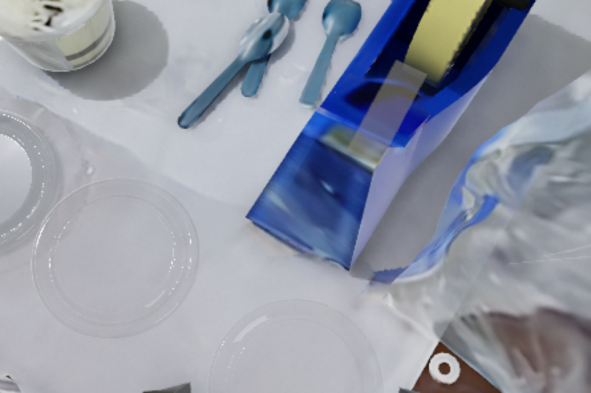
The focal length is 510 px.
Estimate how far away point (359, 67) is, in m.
0.220
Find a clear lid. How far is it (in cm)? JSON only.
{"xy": [116, 274], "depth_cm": 24.5}
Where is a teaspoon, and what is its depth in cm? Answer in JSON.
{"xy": [256, 37], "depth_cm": 27.4}
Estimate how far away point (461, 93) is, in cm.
21.6
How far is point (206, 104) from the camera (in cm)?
26.9
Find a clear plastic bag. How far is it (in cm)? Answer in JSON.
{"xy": [565, 203], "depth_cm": 19.3}
